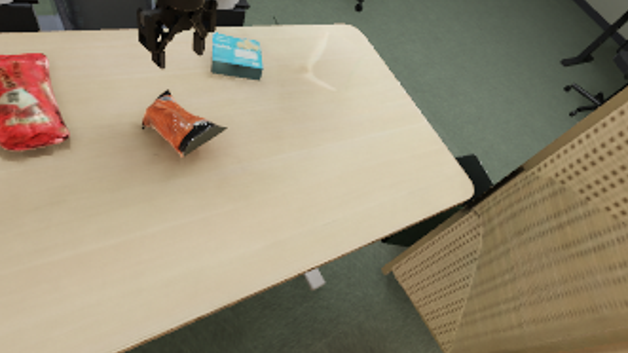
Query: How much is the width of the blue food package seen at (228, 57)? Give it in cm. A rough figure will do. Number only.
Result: 12
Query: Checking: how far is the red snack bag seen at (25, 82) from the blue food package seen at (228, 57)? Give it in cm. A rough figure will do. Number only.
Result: 40
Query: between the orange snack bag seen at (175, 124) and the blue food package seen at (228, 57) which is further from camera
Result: blue food package
